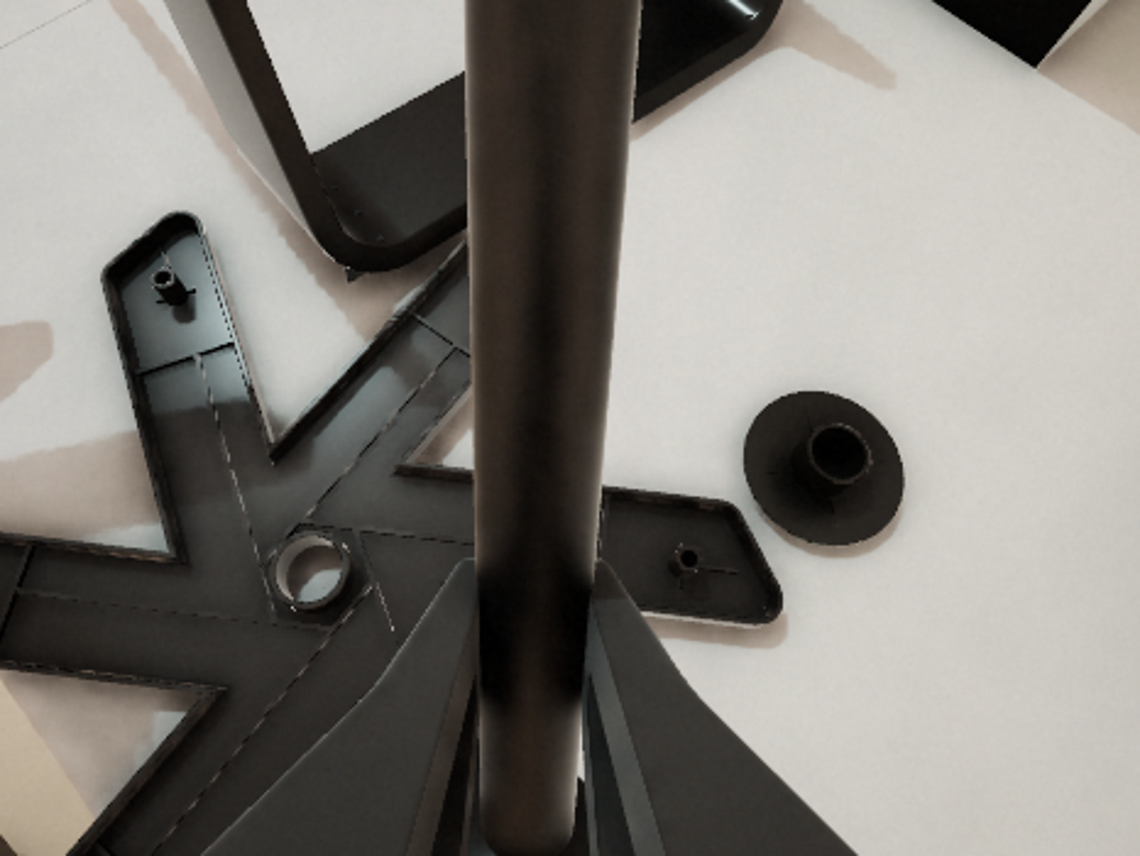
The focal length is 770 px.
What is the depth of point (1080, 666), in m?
0.23
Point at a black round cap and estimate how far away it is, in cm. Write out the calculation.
Pixel: (808, 475)
Opposite edges: (743, 468), (902, 468)
Span in pixels = 902 − 743 = 159 px
Actual span ≈ 5.1 cm
Depth = focal length × actual span ÷ span in pixels = 770 × 5.1 ÷ 159 = 24.7 cm
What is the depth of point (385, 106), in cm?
29.8
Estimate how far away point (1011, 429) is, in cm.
25.6
